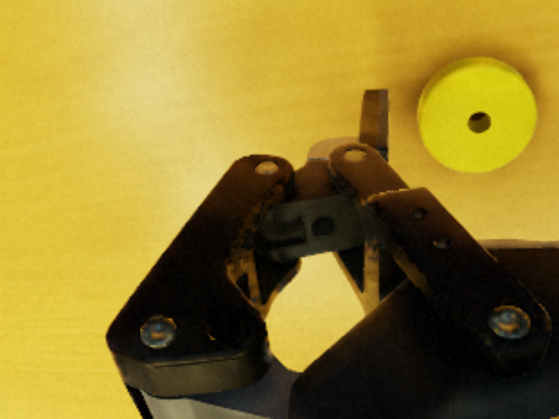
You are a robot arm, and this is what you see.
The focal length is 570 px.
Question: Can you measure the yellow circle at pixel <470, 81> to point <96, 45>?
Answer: 12.3 cm

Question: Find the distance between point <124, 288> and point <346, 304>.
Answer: 9.6 cm

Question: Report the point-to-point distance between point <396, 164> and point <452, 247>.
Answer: 10.6 cm

